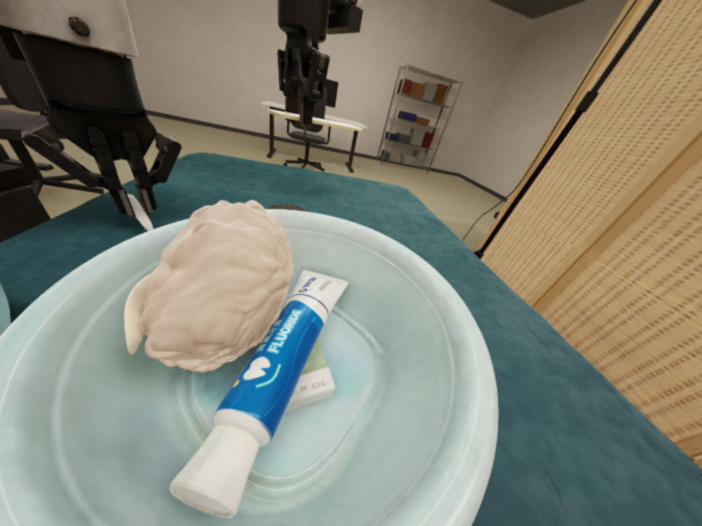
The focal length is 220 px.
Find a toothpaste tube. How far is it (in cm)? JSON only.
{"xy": [314, 295], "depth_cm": 20.2}
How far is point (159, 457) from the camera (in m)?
0.12
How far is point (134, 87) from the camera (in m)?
0.23
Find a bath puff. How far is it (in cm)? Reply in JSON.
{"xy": [207, 278], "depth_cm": 11.5}
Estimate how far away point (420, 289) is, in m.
0.20
